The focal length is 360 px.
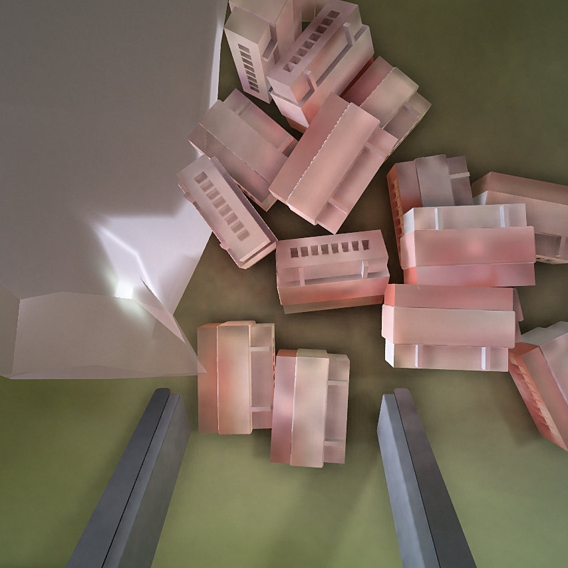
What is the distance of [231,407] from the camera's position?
0.342ft

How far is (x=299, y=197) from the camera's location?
0.09 metres

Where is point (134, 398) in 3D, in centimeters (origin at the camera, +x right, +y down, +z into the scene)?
(-4.8, 3.7, 12.0)

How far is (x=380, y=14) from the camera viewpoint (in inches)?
4.55

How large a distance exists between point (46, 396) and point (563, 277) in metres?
0.17

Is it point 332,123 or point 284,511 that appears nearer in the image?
point 332,123

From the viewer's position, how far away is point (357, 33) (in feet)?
0.32

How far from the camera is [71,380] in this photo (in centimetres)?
12.1

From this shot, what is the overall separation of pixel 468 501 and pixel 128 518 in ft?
0.33

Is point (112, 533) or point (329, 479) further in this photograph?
point (329, 479)

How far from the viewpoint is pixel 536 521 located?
0.11 meters

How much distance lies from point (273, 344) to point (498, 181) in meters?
0.08

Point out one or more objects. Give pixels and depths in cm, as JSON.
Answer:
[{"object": "connector housing", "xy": [320, 384], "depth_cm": 10.3}]

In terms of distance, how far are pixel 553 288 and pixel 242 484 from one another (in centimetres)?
11.9

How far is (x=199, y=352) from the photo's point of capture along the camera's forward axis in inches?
4.16

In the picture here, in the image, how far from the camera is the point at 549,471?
0.365ft

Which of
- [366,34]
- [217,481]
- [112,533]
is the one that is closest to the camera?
[112,533]

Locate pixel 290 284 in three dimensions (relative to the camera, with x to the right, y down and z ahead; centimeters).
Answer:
(0.2, 0.0, 9.7)
